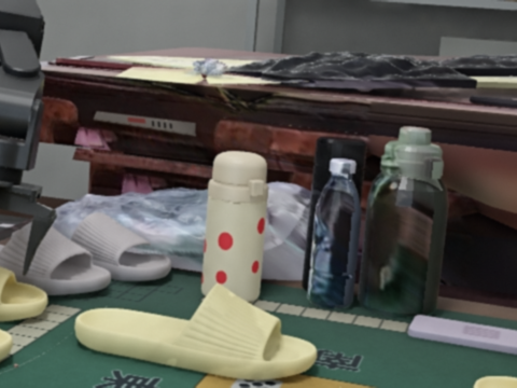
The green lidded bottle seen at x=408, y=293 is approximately 0.10 m in width.
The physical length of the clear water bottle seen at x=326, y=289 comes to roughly 0.17 m.
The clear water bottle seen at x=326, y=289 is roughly 0.06 m across.
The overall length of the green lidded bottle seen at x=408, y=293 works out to 0.21 m.
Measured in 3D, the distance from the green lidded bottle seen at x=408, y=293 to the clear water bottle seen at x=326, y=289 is 0.10 m.
